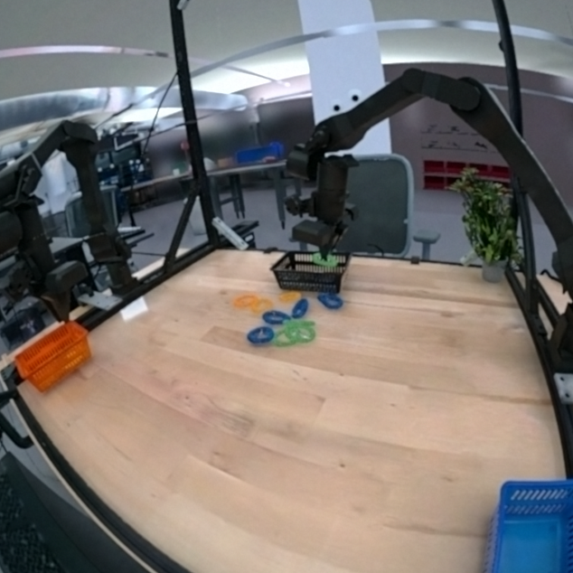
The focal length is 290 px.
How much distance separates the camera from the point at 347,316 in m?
0.50

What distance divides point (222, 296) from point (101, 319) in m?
0.30

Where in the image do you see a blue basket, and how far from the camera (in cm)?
(500, 535), 11.2 cm

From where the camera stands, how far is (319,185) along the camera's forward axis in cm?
50.6

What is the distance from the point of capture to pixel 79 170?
495mm

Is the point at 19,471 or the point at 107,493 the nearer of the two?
the point at 107,493

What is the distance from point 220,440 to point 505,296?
1.883 ft

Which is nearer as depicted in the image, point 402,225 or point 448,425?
point 448,425

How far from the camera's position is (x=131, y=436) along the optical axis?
0.995 ft

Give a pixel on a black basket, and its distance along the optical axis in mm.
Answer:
(301, 282), 584 mm

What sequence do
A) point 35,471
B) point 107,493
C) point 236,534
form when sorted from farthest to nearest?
point 35,471, point 107,493, point 236,534

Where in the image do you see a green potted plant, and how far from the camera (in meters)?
(492, 250), 0.479 meters

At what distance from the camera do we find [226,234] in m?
0.90

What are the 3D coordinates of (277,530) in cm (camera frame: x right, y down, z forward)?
(-0.8, 22.0, 19.9)

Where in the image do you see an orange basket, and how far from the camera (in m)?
(52, 374), 0.381 m

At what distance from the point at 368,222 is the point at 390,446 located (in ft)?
4.42

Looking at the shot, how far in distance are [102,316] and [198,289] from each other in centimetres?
24.3

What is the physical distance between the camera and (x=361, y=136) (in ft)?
1.45

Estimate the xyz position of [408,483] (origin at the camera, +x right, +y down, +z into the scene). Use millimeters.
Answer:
(118, 192, 221)

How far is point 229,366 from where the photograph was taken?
421 millimetres

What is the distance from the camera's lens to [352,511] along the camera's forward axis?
207mm
